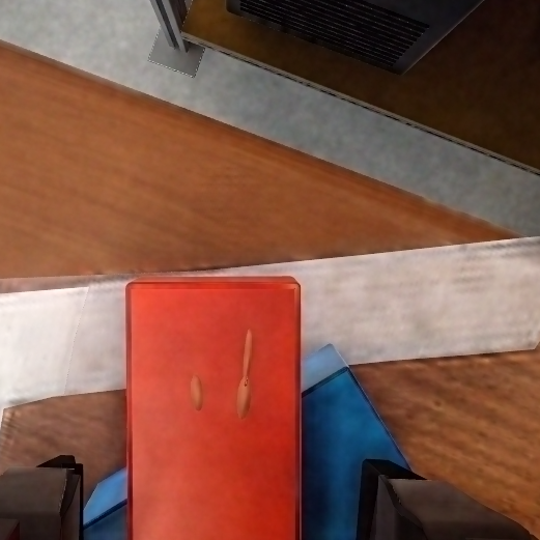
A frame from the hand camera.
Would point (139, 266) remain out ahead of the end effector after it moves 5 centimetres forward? no
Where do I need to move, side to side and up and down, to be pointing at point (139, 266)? 1.8 centimetres left, 4.1 centimetres up
